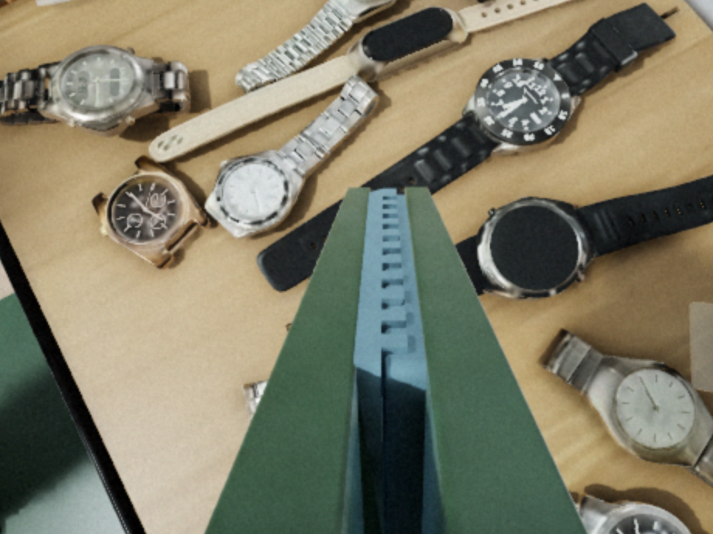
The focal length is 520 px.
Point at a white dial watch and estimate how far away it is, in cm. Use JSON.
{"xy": [633, 389], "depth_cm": 21.2}
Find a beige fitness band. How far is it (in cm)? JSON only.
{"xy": [375, 50], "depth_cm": 25.2}
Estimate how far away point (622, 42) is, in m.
0.248
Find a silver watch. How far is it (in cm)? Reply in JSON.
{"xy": [261, 201], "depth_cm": 23.4}
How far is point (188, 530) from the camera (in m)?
0.214
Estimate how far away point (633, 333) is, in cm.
23.1
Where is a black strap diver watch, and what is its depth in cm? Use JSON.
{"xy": [499, 123], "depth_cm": 24.2}
